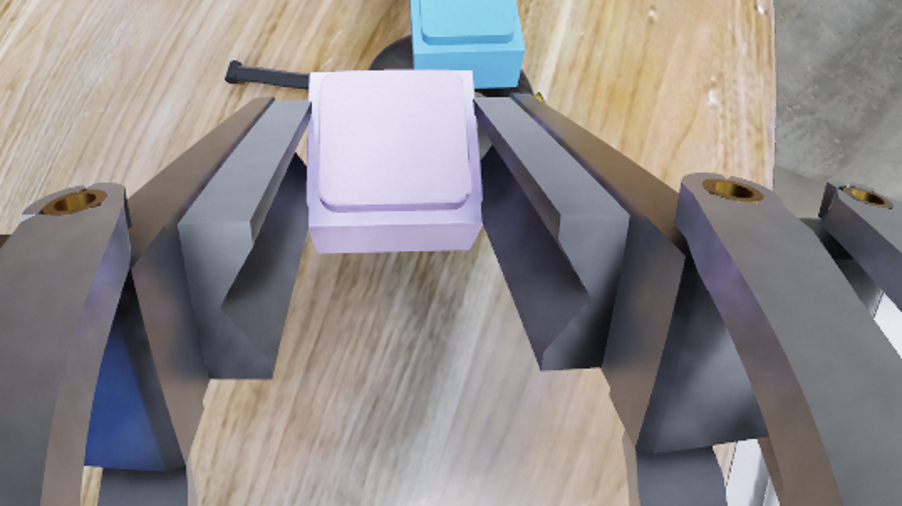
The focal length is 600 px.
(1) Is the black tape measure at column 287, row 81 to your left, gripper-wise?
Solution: yes
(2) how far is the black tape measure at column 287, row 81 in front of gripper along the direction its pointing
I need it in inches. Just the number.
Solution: 5.2
